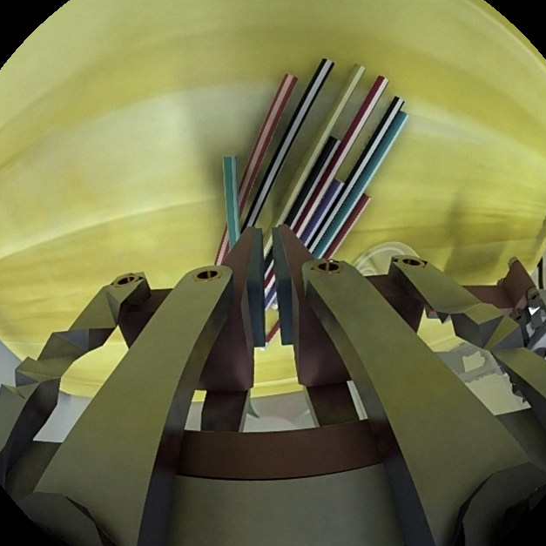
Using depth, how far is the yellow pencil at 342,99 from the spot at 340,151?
1.2in

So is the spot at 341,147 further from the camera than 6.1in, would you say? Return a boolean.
false

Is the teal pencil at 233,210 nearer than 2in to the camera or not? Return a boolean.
false

